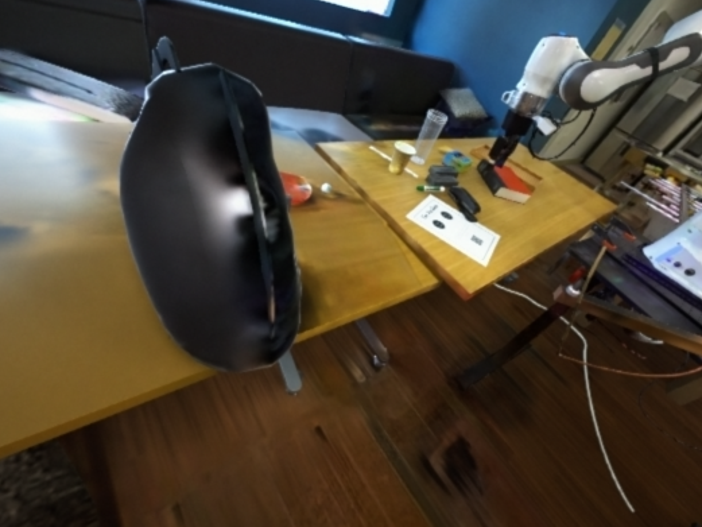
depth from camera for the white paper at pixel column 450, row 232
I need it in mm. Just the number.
999
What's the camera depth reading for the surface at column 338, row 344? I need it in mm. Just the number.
1482
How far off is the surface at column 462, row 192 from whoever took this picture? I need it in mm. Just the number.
1116
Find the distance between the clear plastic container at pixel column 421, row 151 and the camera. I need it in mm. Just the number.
1261
